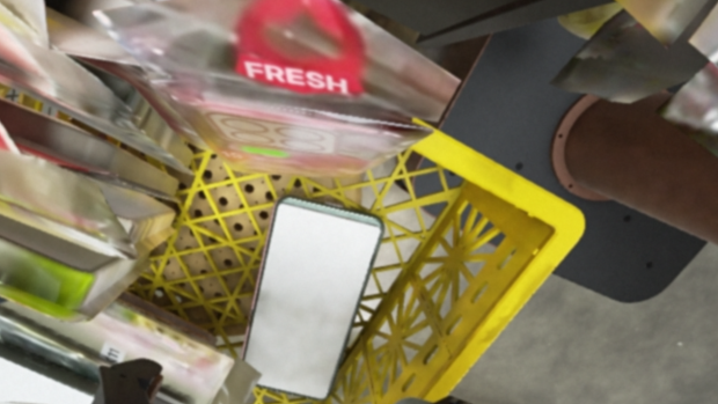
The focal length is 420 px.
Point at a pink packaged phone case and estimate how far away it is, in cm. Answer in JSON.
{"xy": [306, 114], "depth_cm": 13.4}
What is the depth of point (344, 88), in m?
0.12
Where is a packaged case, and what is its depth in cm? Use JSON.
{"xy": [26, 70], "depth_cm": 14.1}
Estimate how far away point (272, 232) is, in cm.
30.6
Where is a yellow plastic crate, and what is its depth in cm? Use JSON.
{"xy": [542, 249], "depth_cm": 20.4}
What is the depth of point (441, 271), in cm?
28.7
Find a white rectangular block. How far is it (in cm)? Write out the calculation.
Location: (300, 298)
Opposite edges: (260, 290), (352, 313)
Apparent span = sqrt((352 - 260)**2 + (313 - 290)**2) = 95 px
True span ~ 7.4 cm
Depth = focal length * true span / apparent span = 420 * 7.4 / 95 = 32.7 cm
